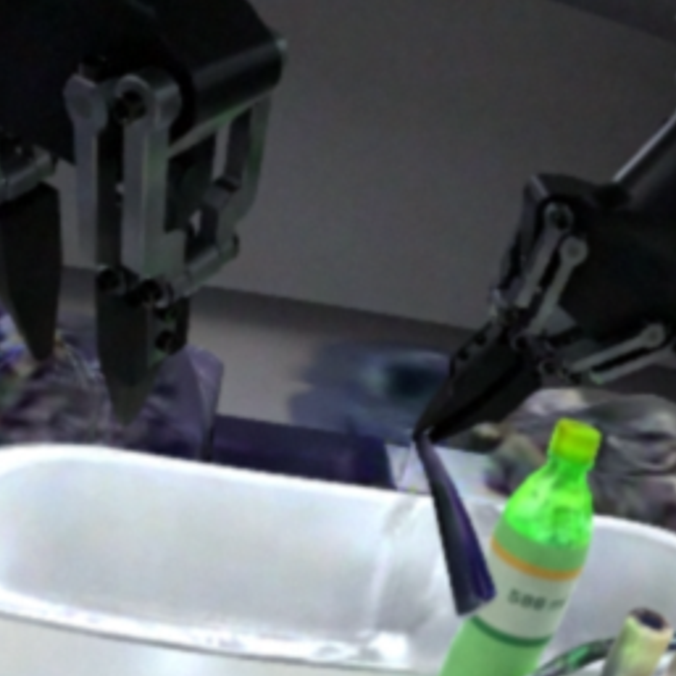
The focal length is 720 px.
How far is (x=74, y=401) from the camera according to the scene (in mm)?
1611

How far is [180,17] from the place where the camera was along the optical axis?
4.20 inches

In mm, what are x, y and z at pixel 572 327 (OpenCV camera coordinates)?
(101, -5, 297)

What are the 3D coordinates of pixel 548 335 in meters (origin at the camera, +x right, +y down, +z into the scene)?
(0.091, -0.002, 0.300)

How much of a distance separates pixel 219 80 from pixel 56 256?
104mm

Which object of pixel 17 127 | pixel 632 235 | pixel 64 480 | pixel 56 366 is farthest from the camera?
pixel 56 366

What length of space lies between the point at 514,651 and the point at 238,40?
0.434 metres

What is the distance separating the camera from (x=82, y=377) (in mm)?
1711

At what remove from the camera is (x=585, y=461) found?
427 mm

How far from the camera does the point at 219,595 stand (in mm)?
819

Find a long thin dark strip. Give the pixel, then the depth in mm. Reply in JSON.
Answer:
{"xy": [474, 579], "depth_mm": 232}

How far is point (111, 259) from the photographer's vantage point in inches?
5.51

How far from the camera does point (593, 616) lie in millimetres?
895

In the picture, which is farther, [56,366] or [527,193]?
[56,366]

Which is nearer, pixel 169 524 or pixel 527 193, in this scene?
pixel 527 193

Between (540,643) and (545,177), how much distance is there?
1.047ft

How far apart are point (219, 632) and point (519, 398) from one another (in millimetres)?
654

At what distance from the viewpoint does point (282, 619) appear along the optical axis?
832 mm
